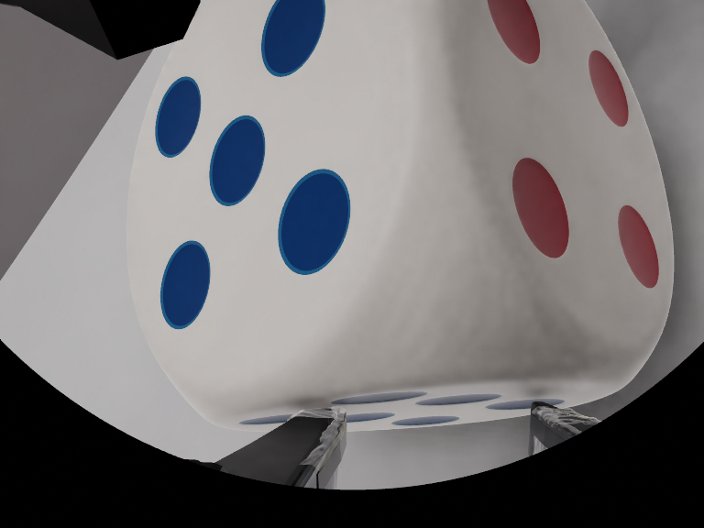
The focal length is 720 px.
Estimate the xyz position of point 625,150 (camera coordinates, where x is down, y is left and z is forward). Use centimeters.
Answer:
(-2.1, -5.2, 13.6)

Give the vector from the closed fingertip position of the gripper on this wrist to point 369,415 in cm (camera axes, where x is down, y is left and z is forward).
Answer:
(0.2, 1.1, 1.7)

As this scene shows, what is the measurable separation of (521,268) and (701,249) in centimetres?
9.4

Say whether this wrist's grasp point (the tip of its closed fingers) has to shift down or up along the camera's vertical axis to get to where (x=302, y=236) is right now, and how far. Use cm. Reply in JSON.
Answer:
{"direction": "up", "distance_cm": 3.3}

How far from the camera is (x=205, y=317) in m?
0.118

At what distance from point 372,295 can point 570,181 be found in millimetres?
41

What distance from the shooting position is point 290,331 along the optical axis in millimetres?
102

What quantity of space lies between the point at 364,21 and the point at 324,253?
0.110 feet

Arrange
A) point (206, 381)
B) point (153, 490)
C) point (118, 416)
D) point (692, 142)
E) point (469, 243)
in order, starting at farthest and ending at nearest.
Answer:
point (118, 416) → point (692, 142) → point (206, 381) → point (469, 243) → point (153, 490)

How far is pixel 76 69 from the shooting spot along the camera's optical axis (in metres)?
0.678

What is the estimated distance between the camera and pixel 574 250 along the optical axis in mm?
108

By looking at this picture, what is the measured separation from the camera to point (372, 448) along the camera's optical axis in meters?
0.196

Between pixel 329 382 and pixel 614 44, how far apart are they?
15.5 centimetres

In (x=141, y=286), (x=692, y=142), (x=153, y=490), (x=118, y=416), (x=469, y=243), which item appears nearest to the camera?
(x=153, y=490)

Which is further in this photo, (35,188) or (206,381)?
(35,188)

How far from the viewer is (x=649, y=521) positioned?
0.017 metres

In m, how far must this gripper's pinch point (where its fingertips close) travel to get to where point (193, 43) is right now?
0.083

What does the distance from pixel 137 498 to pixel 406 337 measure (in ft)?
0.262

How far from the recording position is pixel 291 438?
0.099 metres

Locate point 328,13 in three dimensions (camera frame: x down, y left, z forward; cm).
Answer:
(-3.8, 0.4, 10.9)

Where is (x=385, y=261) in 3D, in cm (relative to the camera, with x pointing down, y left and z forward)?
(0.0, -0.4, 9.4)

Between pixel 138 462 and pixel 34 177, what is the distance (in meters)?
0.739

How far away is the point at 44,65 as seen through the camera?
659 mm

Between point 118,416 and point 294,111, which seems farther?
point 118,416

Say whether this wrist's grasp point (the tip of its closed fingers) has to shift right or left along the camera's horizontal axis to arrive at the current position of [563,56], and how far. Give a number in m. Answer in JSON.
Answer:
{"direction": "right", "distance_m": 0.022}

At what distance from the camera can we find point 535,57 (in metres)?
0.117

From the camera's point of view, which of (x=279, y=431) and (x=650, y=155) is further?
(x=650, y=155)
